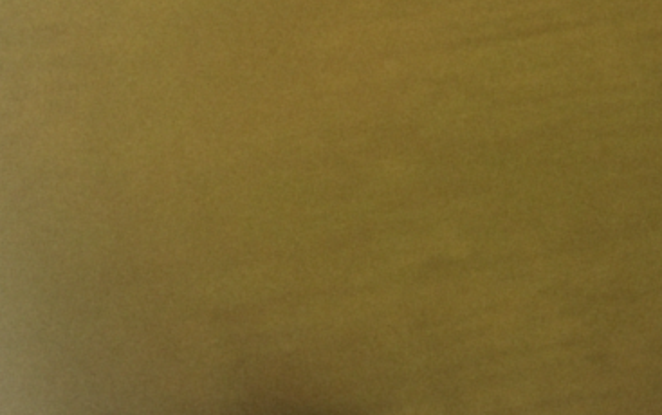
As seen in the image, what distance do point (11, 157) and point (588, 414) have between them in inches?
4.81

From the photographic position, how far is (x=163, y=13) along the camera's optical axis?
195mm

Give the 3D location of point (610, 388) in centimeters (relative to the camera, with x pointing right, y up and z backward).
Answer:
(5.4, -3.5, -19.7)

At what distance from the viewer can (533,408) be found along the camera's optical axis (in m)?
0.196

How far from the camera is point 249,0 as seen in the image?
19.6 cm

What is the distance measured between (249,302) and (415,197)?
0.038 meters

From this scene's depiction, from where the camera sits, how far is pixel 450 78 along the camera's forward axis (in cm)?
19.7

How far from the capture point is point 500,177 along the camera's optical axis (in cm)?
19.7

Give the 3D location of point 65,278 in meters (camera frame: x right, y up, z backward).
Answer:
(-0.051, -0.014, -0.193)

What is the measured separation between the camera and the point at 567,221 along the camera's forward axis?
198 mm

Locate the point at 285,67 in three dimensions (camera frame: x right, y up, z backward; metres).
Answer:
(-0.009, 0.027, -0.196)

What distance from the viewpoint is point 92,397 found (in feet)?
0.631

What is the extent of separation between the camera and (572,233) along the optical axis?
198 mm

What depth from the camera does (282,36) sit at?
0.196 m

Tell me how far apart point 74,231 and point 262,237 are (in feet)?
0.119
